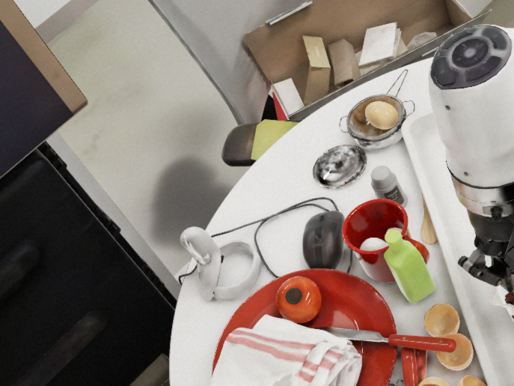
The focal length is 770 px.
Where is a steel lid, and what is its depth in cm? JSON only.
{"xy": [337, 163], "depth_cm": 123.5}
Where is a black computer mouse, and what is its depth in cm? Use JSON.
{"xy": [324, 239], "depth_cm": 110.7}
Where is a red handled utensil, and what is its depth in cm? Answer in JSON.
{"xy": [429, 343], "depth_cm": 92.8}
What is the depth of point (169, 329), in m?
1.584
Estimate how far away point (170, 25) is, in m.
1.432
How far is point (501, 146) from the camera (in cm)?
67.2
